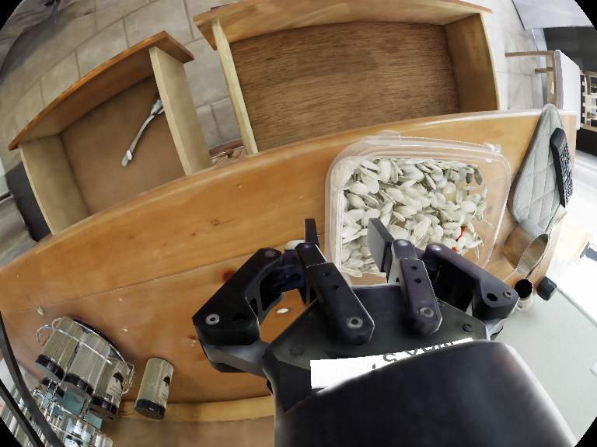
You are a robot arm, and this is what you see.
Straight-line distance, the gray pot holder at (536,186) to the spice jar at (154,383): 64.0 cm.
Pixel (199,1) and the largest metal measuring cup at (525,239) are 132.1 cm apart.
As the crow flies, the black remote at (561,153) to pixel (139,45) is 63.6 cm.
